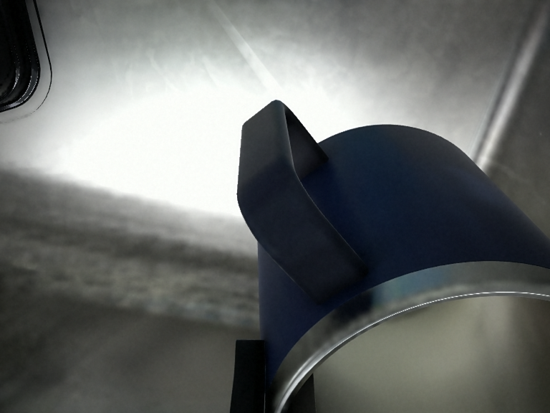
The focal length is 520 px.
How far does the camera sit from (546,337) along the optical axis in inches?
5.92

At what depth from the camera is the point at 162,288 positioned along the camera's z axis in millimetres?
364

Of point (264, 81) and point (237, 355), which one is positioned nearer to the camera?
point (237, 355)

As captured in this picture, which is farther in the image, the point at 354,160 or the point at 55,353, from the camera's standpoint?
the point at 55,353

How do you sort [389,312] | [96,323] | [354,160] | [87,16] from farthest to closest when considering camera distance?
1. [96,323]
2. [87,16]
3. [354,160]
4. [389,312]

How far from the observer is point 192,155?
13.17 inches

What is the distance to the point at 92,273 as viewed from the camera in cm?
36.1

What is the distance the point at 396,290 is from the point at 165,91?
248mm

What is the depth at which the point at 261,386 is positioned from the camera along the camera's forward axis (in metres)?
0.119

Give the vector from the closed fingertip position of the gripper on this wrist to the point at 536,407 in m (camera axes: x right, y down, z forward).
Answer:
(0.076, 0.015, 0.011)

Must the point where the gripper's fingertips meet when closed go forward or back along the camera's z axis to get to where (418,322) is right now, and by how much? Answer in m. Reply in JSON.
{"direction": "forward", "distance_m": 0.065}

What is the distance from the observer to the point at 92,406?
0.931ft

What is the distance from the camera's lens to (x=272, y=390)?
0.114 m

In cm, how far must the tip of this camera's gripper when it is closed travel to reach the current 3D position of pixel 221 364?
19.9

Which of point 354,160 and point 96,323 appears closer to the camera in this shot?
point 354,160

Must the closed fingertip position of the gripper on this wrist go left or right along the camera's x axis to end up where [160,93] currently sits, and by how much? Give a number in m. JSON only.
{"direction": "left", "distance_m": 0.070}

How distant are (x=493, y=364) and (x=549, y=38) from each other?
201 millimetres

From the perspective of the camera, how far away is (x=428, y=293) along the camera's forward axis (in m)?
0.098

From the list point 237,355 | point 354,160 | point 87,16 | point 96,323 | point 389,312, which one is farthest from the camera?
point 96,323

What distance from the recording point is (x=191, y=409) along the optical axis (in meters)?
0.294

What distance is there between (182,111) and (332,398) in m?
0.209

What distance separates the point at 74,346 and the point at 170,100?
0.528ft

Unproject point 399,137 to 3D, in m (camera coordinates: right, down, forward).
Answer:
(0.040, -0.022, 0.167)

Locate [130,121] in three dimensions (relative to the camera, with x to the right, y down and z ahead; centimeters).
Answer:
(-9.0, -5.3, 32.5)

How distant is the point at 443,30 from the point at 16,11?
24.3 centimetres

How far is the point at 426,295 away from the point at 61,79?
28.3 centimetres

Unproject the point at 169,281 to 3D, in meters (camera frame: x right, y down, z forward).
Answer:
(-0.075, 0.053, 0.366)
